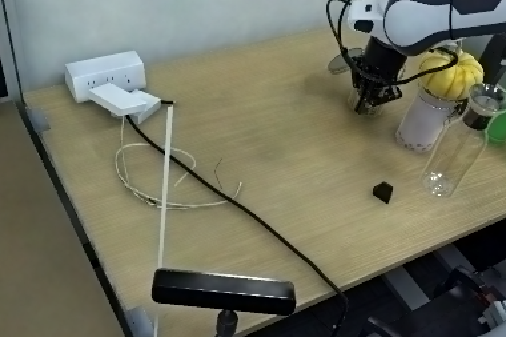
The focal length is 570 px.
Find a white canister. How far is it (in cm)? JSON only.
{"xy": [432, 117], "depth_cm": 125.4}
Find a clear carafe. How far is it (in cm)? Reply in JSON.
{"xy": [458, 151], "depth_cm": 114.1}
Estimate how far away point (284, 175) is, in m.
1.239
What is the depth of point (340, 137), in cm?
133.6
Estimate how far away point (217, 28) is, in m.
1.475
